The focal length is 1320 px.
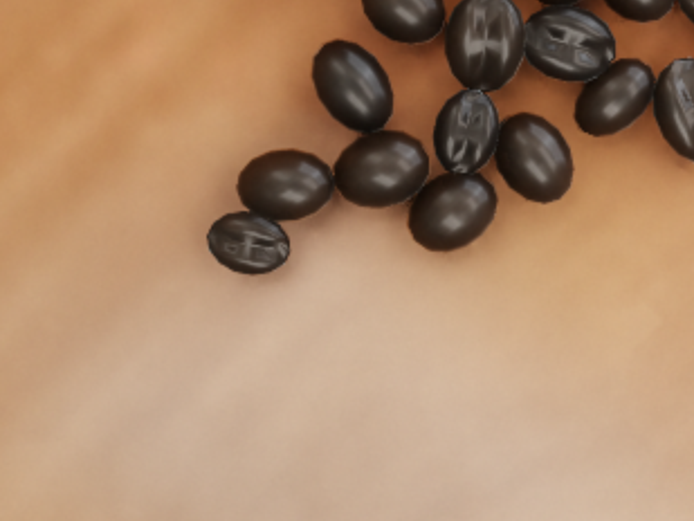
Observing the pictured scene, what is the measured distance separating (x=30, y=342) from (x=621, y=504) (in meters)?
0.07

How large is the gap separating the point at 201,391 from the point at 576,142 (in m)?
0.05

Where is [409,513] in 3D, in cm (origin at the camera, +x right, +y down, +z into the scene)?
(0.7, 2.8, 14.6)

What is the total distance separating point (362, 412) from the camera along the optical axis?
0.471 ft

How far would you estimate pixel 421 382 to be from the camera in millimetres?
143

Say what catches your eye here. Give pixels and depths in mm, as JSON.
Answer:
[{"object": "bean", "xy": [239, 236], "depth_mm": 136}]

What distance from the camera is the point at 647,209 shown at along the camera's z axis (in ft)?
0.45

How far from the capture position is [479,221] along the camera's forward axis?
0.13 meters

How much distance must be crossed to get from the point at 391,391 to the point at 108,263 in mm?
33

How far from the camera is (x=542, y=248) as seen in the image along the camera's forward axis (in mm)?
139

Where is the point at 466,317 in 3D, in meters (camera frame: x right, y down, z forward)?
(0.013, 0.006, 0.141)

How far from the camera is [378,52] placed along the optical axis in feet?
0.44

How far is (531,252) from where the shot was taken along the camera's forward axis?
139 millimetres

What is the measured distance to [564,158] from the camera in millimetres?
133
